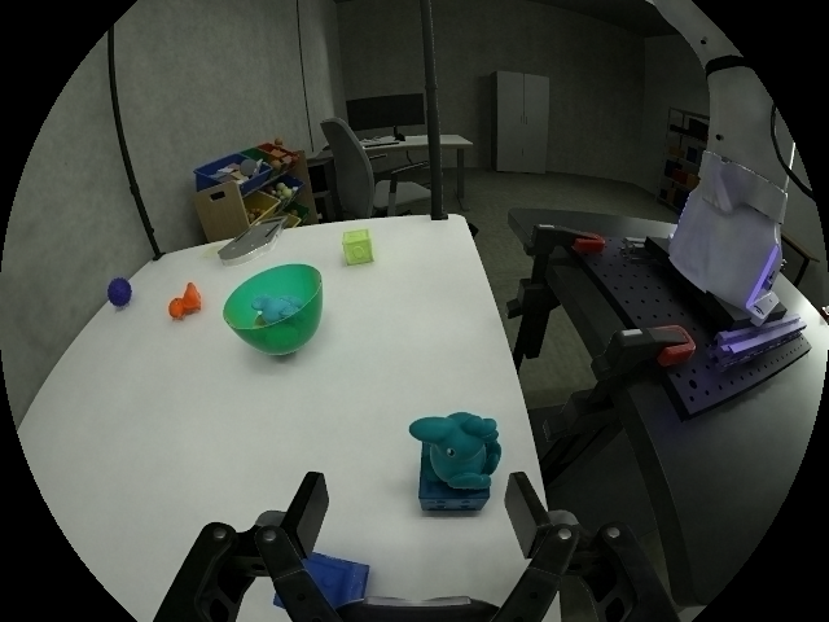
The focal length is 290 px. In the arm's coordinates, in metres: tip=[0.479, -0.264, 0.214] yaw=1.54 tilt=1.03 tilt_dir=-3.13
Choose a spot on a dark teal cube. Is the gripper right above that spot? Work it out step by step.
Dark teal cube: pixel (443, 495)
Where the gripper would land: (425, 517)
Error right in the picture ~ 0.016 m
Error up in the picture ~ 0.007 m
Picture right, in the arm's axes = (cos(yaw), sin(yaw)) = (cos(1.54), sin(1.54)) = (0.031, 1.000)
Picture up, in the arm's axes = (-sin(yaw), cos(yaw)) = (-1.000, 0.031)
Move = error right * picture right + error up * picture up = 0.016 * (0.031, 1.000) + 0.007 * (-1.000, 0.031) = (-0.007, 0.016) m
Goal = tip + move = (0.479, -0.264) + (-0.007, 0.016) = (0.472, -0.248) m
Length of the move = sqrt((-0.007)**2 + 0.016**2) = 0.017 m
Lined up (within 0.02 m)? 0.017 < 0.02, so yes
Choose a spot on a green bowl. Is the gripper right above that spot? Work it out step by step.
Green bowl: pixel (266, 342)
Where the gripper would land: (425, 517)
Error right in the picture ~ -0.192 m
Error up in the picture ~ 0.178 m
Picture right, in the arm's axes = (cos(yaw), sin(yaw)) = (cos(1.54), sin(1.54)) = (0.031, 1.000)
Picture up, in the arm's axes = (-sin(yaw), cos(yaw)) = (-1.000, 0.031)
Move = error right * picture right + error up * picture up = -0.192 * (0.031, 1.000) + 0.178 * (-1.000, 0.031) = (-0.184, -0.186) m
Goal = tip + move = (0.479, -0.264) + (-0.184, -0.186) = (0.295, -0.450) m
Length of the move = sqrt((-0.184)**2 + (-0.186)**2) = 0.262 m
Lined up (within 0.02 m)? 0.262 >= 0.02, so no
